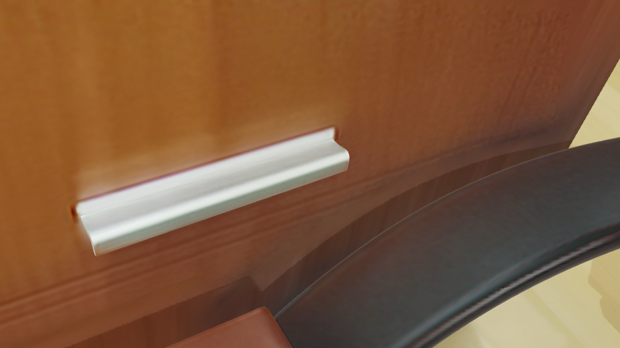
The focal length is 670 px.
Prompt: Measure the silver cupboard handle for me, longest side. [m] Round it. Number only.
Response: 0.10

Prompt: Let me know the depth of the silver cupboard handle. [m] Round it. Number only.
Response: 0.25

